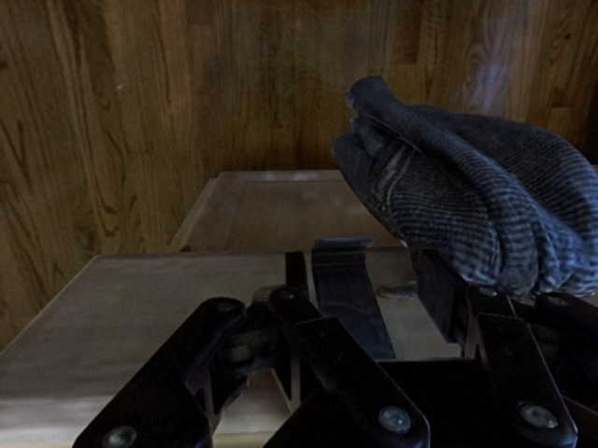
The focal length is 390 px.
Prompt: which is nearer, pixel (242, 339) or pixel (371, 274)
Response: Pixel (242, 339) is closer to the camera.

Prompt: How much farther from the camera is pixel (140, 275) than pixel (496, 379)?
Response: By about 143 millimeters.

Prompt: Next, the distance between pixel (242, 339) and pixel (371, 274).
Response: Best guess: 122 millimeters.

